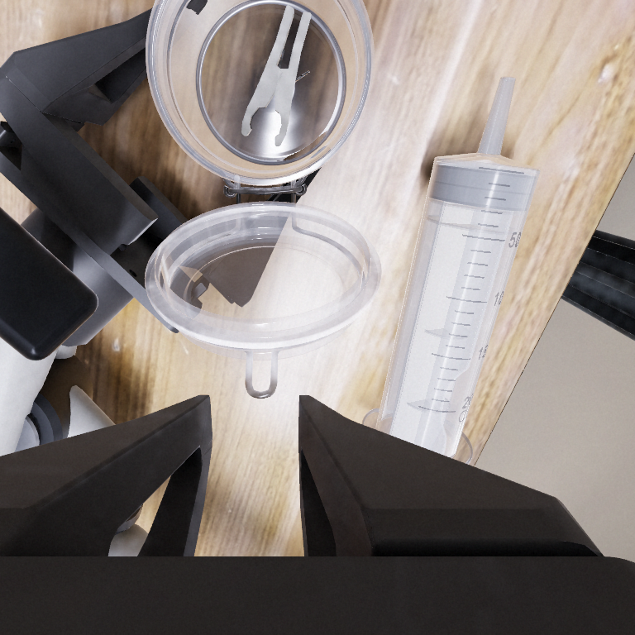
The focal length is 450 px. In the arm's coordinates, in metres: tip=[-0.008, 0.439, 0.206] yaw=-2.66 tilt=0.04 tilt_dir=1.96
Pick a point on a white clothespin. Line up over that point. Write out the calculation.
White clothespin: pixel (283, 82)
Where the gripper would land: (272, 261)
Error right in the picture ≈ 0.006 m
Error up in the picture ≈ 0.092 m
Picture right, in the arm's axes = (cos(yaw), sin(yaw)) = (cos(-2.66), sin(-2.66)) = (-0.886, -0.463)
Picture up, in the arm's axes = (-sin(yaw), cos(yaw)) = (0.463, -0.886)
Move = error right × picture right + error up × picture up = 0.006 × (-0.886, -0.463) + 0.092 × (0.463, -0.886) = (0.037, -0.084) m
Target = tip + move = (-0.008, 0.439) + (0.037, -0.084) = (0.029, 0.355) m
Distance to move = √(0.037² + (-0.084)²) = 0.092 m
Lined up already (within 0.02 m)? 0.092 ≥ 0.02, so no
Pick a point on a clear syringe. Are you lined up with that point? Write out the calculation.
Clear syringe: pixel (457, 202)
Where the gripper would land: (272, 261)
Error right in the picture ≈ 0.087 m
Error up in the picture ≈ 0.039 m
Picture right, in the arm's axes = (cos(yaw), sin(yaw)) = (cos(-2.66), sin(-2.66)) = (-0.886, -0.463)
Picture up, in the arm's axes = (-sin(yaw), cos(yaw)) = (0.463, -0.886)
Move = error right × picture right + error up × picture up = 0.087 × (-0.886, -0.463) + 0.039 × (0.463, -0.886) = (-0.059, -0.075) m
Target = tip + move = (-0.008, 0.439) + (-0.059, -0.075) = (-0.067, 0.364) m
Distance to move = √((-0.059)² + (-0.075)²) = 0.095 m
Lined up (within 0.02 m)? 0.095 ≥ 0.02, so no
